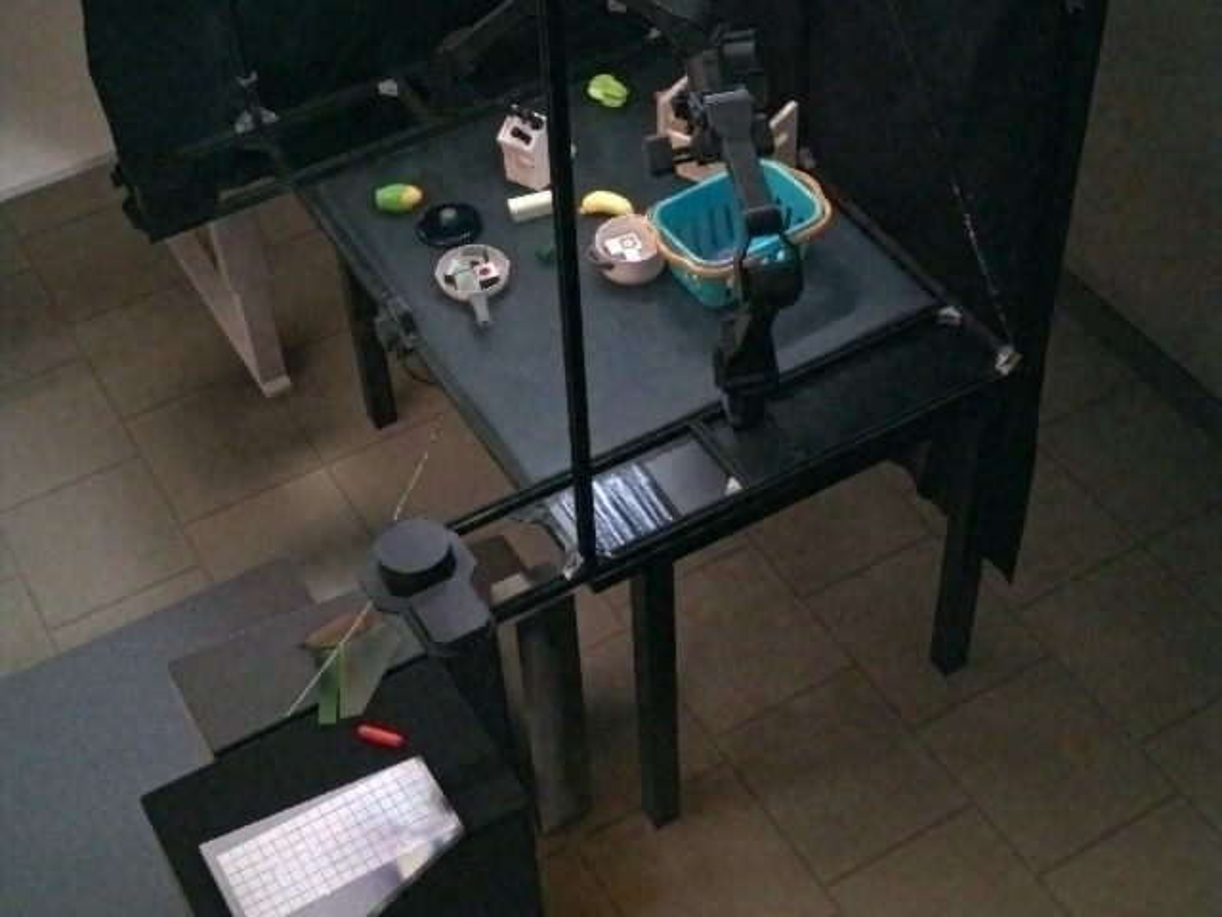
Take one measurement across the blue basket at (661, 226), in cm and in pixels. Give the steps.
Actual size ≈ 18.8 cm
Edges: (683, 192), (732, 299)
Size in pixels = √((732 − 683)² + (299 − 192)²) = 118 px
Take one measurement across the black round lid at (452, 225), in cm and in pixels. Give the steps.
Actual size ≈ 11.4 cm
Edges: (416, 225), (484, 225)
Size in pixels = 484 − 416 = 68 px
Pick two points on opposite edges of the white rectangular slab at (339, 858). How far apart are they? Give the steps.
Actual size ≈ 33.1 cm
Edges: (227, 905), (454, 812)
Size in pixels = √((454 − 227)² + (905 − 812)²) = 245 px
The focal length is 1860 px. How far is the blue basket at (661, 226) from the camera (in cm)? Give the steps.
Depth = focal length × actual size ÷ size in pixels = 1860 × 18.8 ÷ 118 = 296.3 cm
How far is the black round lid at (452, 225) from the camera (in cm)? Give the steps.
Depth = focal length × actual size ÷ size in pixels = 1860 × 11.4 ÷ 68 = 311.8 cm
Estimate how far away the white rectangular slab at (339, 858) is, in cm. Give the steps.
Depth = focal length × actual size ÷ size in pixels = 1860 × 33.1 ÷ 245 = 251.3 cm
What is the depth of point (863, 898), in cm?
308.3
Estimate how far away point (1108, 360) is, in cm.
391.4
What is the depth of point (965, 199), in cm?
279.8
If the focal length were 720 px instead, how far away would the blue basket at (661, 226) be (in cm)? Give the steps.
Depth = focal length × actual size ÷ size in pixels = 720 × 18.8 ÷ 118 = 114.7 cm
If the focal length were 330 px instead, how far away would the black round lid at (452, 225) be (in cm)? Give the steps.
Depth = focal length × actual size ÷ size in pixels = 330 × 11.4 ÷ 68 = 55.3 cm
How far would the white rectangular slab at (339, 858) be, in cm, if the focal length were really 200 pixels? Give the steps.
Depth = focal length × actual size ÷ size in pixels = 200 × 33.1 ÷ 245 = 27.0 cm
